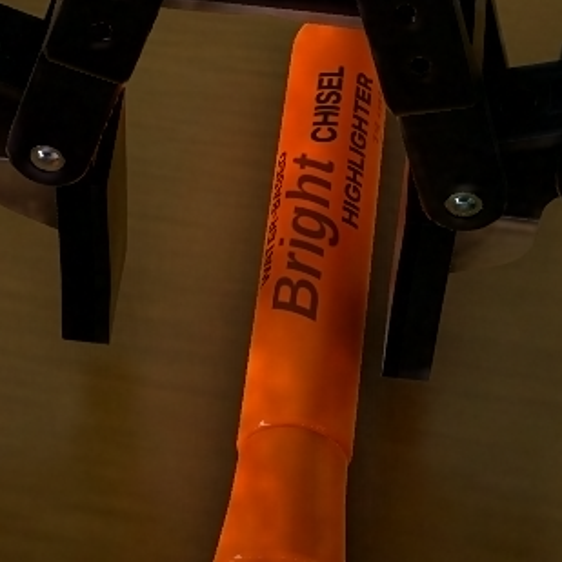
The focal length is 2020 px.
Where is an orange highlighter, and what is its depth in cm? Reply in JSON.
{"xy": [317, 388], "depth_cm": 30.9}
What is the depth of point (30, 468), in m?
0.32
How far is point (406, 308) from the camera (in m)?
0.30
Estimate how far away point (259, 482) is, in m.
0.30
